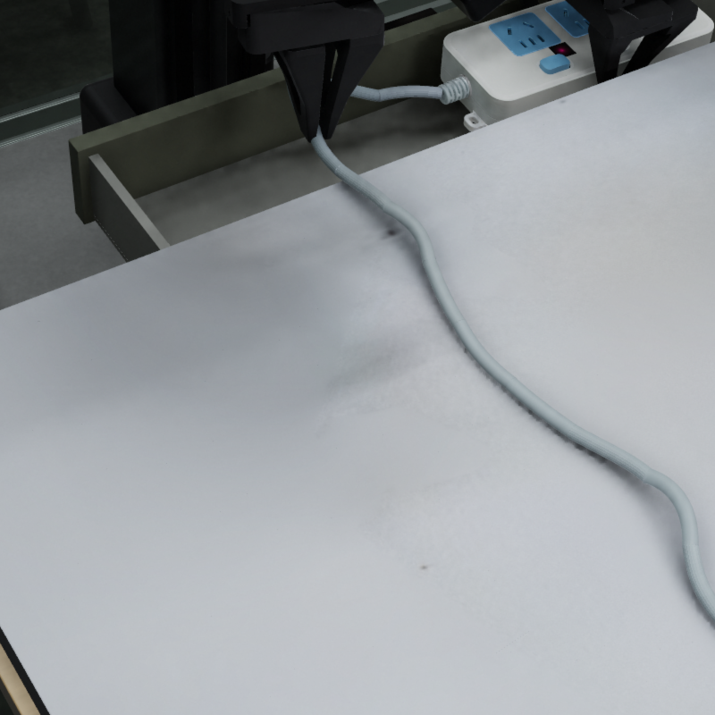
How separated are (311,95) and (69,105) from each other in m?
1.063

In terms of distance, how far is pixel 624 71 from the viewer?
3.147ft

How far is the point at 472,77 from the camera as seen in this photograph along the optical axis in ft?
3.083

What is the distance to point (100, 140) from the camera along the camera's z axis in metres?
0.895

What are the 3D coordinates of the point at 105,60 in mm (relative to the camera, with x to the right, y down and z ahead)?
(-300, -354, 1906)

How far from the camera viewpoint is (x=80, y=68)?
189.3cm

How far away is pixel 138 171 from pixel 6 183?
573 millimetres

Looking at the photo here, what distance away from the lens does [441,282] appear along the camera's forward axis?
770 millimetres

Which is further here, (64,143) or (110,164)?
(64,143)

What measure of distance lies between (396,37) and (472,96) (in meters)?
0.066

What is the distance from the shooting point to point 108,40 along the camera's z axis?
193.2cm

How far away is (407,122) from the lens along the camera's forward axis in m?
0.998

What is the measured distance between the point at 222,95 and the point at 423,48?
0.460 ft

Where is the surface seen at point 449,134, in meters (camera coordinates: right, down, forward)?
(0.057, -0.139, 0.992)

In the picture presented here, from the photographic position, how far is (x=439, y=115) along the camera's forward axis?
3.294 ft

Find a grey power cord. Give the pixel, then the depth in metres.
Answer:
(631,461), 0.699 metres

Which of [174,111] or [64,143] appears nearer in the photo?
[174,111]
